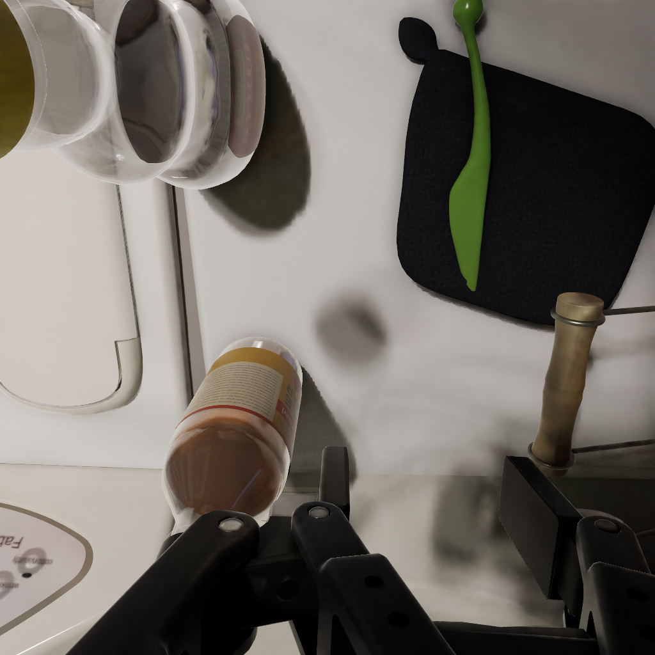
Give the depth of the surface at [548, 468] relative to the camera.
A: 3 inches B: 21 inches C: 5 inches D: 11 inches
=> D
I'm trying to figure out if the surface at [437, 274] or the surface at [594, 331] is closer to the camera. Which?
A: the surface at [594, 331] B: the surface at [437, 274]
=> A
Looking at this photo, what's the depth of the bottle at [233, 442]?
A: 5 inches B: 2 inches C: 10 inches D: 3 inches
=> C
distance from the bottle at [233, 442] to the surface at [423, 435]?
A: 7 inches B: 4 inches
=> A
